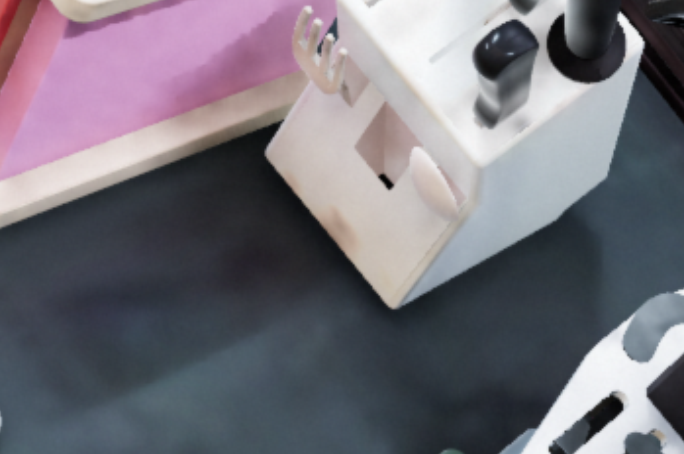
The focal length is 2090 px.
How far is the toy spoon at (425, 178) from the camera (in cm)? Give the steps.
Physical size ~ 2.4 cm
Edges: (411, 154), (451, 220)
Apparent size = sqrt((451 - 411)**2 + (220 - 154)**2) = 77 px
Depth = focal length * physical size / apparent size = 2090 * 2.4 / 77 = 65.1 cm
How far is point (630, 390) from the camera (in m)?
0.575
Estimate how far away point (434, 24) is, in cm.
62.4
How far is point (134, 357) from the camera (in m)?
0.649
